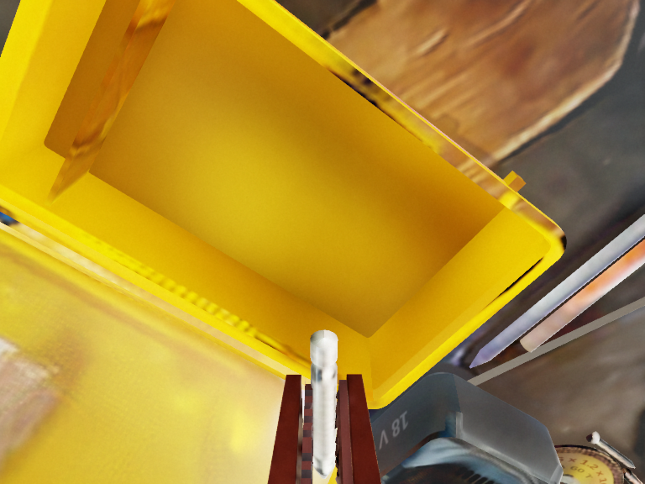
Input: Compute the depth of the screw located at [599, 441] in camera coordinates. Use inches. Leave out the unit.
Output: 10.2
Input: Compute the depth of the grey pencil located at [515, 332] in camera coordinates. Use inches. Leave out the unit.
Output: 8.8
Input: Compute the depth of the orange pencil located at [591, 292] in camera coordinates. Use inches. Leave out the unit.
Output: 8.3
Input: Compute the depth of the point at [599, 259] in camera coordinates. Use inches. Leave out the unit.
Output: 8.0
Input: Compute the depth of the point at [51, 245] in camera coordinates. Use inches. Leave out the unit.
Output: 6.5
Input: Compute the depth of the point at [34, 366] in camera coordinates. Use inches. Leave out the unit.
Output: 6.5
